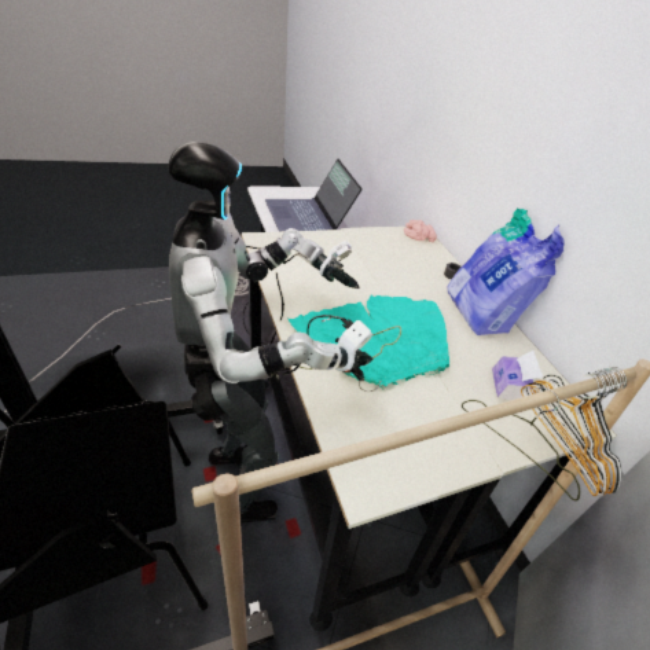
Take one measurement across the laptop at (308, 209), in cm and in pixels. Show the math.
Physical size ≈ 42.9 cm
Opposite edges: (276, 228), (357, 182)
Apparent size = √((357 - 276)² + (228 - 182)²) = 93 px
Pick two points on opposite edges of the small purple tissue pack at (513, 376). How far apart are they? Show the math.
Physical size ≈ 13.3 cm
Opposite edges: (493, 380), (541, 371)
Apparent size = √((541 - 493)² + (380 - 371)²) = 49 px
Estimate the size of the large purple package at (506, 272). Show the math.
Physical size ≈ 33.0 cm
Opposite edges: (466, 321), (537, 237)
Apparent size = √((537 - 466)² + (321 - 237)²) = 110 px
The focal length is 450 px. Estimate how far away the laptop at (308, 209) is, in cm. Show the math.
Distance = focal length · physical size / apparent size = 450 · 42.9 / 93 = 207.6 cm
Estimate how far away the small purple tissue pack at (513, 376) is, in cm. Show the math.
Distance = focal length · physical size / apparent size = 450 · 13.3 / 49 = 122.1 cm
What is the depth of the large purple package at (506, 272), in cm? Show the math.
Distance = focal length · physical size / apparent size = 450 · 33.0 / 110 = 135.0 cm
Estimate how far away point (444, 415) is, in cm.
117.6
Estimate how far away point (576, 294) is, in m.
1.30
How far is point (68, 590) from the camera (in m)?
1.09
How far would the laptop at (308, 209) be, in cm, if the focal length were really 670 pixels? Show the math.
Distance = focal length · physical size / apparent size = 670 · 42.9 / 93 = 309.1 cm
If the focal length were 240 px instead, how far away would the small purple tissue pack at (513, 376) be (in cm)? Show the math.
Distance = focal length · physical size / apparent size = 240 · 13.3 / 49 = 65.1 cm
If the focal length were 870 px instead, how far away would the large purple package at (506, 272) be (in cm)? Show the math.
Distance = focal length · physical size / apparent size = 870 · 33.0 / 110 = 261.0 cm
